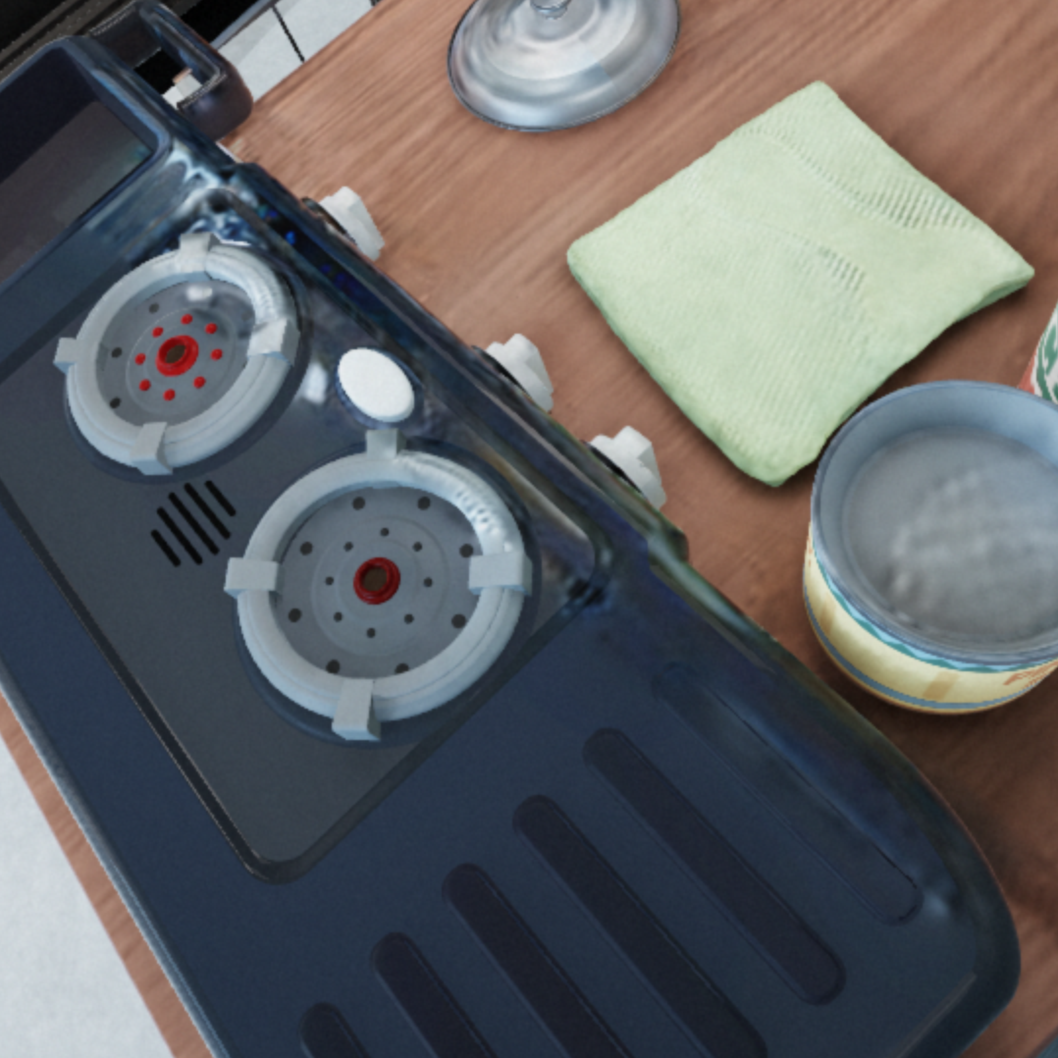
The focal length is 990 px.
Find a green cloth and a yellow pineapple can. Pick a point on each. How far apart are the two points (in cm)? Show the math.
Green cloth: at (780, 344), depth ≈ 30.4 cm
Yellow pineapple can: at (1013, 489), depth ≈ 23.1 cm
Difference across the image ≈ 5.4 cm
Depth difference = 30.4 - 23.1 = 7.3 cm
Distance = √(difference across the image² + depth difference²) = √(5.4² + 7.3²) = 9.1 cm
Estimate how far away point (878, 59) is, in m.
0.345
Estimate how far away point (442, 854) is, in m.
0.239
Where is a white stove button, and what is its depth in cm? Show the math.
Pixel: (387, 381)
Edges: (355, 406), (396, 365)
Span in pixels = √((396 - 355)² + (406 - 365)²) = 58 px
Actual span ≈ 1.7 cm
Distance from the camera = focal length · actual span / span in pixels = 990 · 1.7 / 58 = 29.0 cm
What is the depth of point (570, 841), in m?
0.231
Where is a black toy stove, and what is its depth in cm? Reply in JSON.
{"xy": [705, 913], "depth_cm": 21.9}
